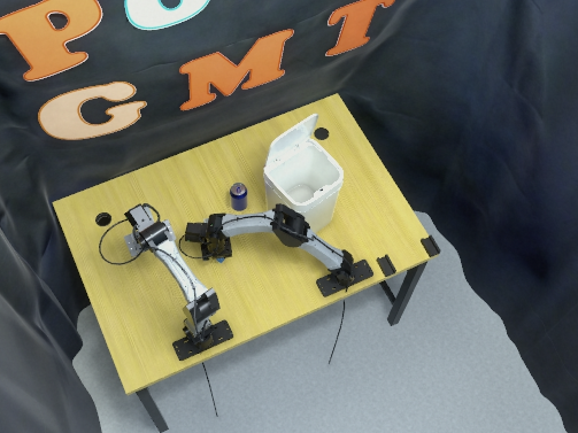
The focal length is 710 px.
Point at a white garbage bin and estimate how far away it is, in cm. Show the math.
Pixel: (320, 183)
Endpoints: (266, 158), (343, 181)
Size in the image = sqrt((343 - 266)^2 + (181 - 158)^2) = 80 px
Physical size: about 26.6 cm
Distance = focal length * physical size / size in the image = 710 * 26.6 / 80 = 236.1 cm
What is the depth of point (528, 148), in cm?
249.8
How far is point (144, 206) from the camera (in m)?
2.067
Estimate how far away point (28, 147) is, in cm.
228.2
